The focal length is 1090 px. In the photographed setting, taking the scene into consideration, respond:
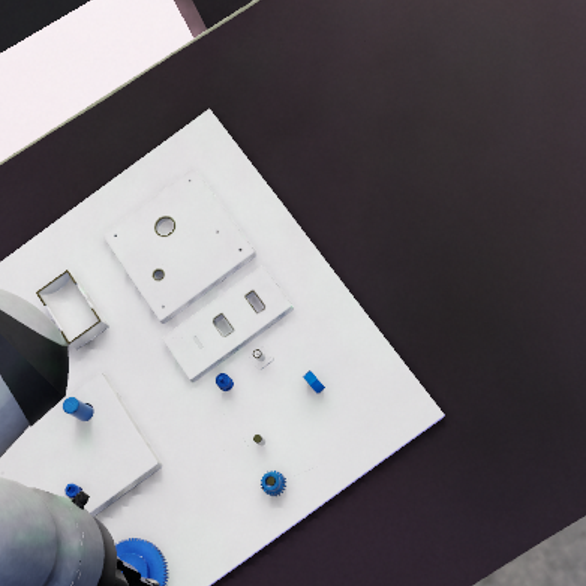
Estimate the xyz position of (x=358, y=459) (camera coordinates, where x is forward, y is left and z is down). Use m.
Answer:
(0.955, -0.057, 0.145)

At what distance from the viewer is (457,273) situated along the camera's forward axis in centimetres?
99.5

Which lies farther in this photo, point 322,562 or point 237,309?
point 237,309

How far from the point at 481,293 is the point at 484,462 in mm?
151

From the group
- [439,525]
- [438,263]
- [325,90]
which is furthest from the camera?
[325,90]

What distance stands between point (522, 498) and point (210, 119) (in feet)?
1.528

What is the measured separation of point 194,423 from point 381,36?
1.375ft

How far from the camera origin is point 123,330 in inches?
40.67

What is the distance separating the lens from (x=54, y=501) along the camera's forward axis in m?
0.729

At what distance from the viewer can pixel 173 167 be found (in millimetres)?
1074

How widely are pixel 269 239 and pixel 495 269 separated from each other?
210mm

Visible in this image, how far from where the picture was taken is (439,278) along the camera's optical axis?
996 millimetres

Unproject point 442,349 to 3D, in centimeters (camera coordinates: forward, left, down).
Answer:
(97.7, -13.2, 5.0)

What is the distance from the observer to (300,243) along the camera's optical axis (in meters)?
1.025

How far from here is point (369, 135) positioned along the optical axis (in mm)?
1051

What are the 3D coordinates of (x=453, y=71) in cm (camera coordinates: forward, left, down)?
(105.4, -15.3, -21.2)

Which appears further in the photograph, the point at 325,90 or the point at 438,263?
the point at 325,90

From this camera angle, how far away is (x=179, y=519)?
3.181ft

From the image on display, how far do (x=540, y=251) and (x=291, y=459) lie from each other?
0.946ft

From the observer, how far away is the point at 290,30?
43.36 inches

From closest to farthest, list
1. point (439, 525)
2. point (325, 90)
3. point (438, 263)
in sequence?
point (439, 525), point (438, 263), point (325, 90)

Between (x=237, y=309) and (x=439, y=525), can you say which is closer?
(x=439, y=525)

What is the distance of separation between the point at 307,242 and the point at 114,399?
23.1cm
